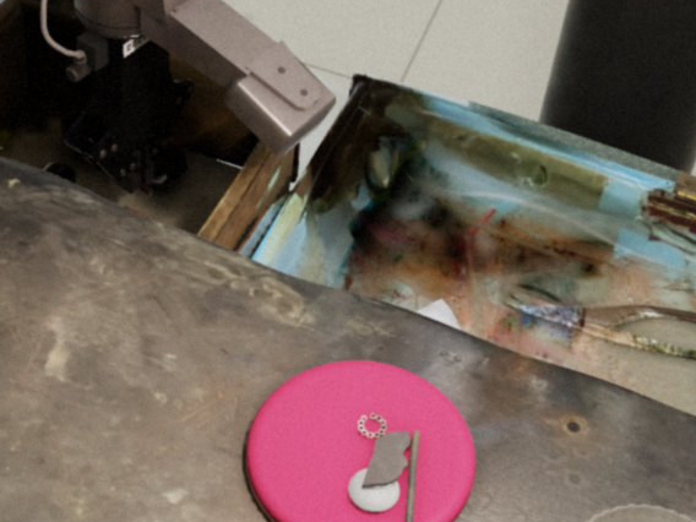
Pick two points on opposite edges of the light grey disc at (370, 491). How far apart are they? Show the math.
Real size ≈ 2.7 cm
Endpoints: (349, 482), (396, 502)
Apparent size = sqrt((396 - 349)^2 + (502 - 482)^2) = 51 px
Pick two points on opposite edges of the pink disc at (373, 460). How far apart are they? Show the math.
Real size ≈ 12.3 cm
Endpoints: (246, 460), (475, 460)
Apparent size = 475 - 246 = 229 px
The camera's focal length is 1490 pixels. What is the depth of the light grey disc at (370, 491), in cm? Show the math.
Distance from the camera = focal length * real size / apparent size = 1490 * 2.7 / 51 = 78.9 cm
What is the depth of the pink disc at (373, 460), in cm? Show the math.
Distance from the camera = focal length * real size / apparent size = 1490 * 12.3 / 229 = 80.0 cm
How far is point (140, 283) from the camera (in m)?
0.870
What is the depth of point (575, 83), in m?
1.102
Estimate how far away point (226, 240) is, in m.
0.954
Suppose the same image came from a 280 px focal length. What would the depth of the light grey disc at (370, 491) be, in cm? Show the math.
Distance from the camera = focal length * real size / apparent size = 280 * 2.7 / 51 = 14.8 cm
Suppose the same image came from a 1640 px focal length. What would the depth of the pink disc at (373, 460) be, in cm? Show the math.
Distance from the camera = focal length * real size / apparent size = 1640 * 12.3 / 229 = 88.1 cm
